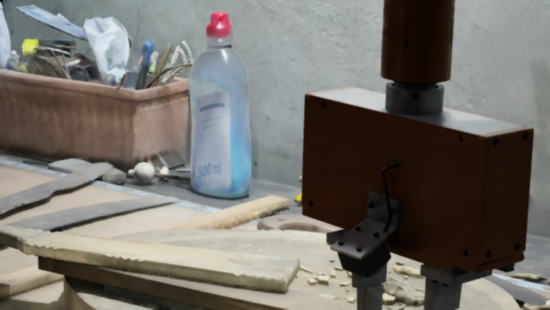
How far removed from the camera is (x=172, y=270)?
1.203 metres

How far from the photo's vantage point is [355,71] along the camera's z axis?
171.1 cm

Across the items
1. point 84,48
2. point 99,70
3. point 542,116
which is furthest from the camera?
point 84,48

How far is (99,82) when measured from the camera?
6.094 feet

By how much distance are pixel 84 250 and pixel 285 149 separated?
0.600 metres

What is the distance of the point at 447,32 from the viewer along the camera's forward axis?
0.847m

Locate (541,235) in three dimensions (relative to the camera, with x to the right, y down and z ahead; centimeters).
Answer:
(30.4, 9.1, 159.3)

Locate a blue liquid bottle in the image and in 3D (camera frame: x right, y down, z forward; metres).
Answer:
[229, 119], at (-0.055, -0.043, 1.697)

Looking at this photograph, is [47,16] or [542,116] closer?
[542,116]

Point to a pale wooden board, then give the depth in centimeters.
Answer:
[251,271], 118.6 centimeters

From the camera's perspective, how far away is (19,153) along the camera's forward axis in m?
1.909

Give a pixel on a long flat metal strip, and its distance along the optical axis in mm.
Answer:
[68,182], 1704 mm

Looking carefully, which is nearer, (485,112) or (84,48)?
(485,112)

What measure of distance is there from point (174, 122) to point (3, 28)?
275 mm

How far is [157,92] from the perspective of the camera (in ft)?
5.904

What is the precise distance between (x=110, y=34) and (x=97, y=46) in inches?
1.06

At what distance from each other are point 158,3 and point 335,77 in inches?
11.82

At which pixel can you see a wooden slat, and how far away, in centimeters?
[156, 302], 120.1 centimeters

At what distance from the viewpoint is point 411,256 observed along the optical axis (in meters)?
0.867

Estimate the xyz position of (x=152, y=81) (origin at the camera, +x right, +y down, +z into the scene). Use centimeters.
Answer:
(-15.9, -9.5, 181.1)

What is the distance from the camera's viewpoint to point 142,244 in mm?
1255
